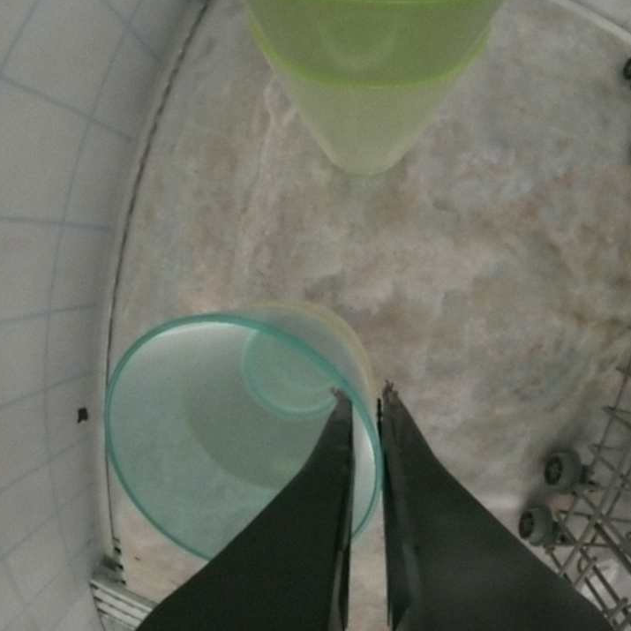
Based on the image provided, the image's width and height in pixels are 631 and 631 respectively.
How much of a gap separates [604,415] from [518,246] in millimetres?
160

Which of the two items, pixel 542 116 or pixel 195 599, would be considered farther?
pixel 542 116

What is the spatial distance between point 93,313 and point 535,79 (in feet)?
1.395

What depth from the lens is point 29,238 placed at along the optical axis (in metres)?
0.205

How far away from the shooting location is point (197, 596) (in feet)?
0.104

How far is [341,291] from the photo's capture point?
0.237 meters

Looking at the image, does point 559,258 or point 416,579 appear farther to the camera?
point 559,258

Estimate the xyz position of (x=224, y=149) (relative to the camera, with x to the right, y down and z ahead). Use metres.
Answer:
(-0.066, -0.116, 0.235)

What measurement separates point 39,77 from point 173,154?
0.395 feet

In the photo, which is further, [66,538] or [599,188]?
[66,538]

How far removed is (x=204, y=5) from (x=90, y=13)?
14.6 centimetres

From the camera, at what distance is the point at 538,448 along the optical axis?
233mm

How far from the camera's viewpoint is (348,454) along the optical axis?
0.064m

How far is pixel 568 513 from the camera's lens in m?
0.197

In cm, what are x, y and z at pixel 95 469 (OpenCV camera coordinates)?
(-24.8, 16.8, 33.4)

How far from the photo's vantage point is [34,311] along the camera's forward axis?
226 millimetres

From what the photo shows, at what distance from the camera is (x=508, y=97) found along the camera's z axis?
207 millimetres
